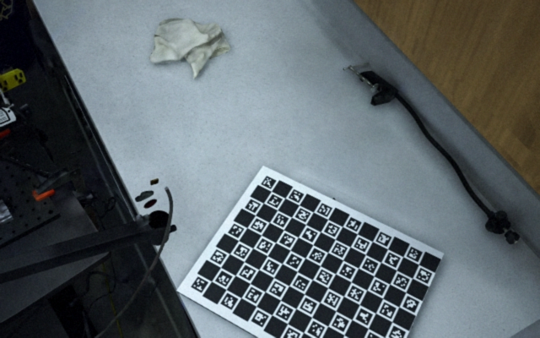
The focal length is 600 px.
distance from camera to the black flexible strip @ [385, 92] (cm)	131
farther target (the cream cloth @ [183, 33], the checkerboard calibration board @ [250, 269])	cream cloth
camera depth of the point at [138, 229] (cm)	78
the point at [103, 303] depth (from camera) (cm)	193
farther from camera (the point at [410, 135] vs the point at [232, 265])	point at [410, 135]
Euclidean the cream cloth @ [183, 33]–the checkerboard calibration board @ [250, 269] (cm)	60
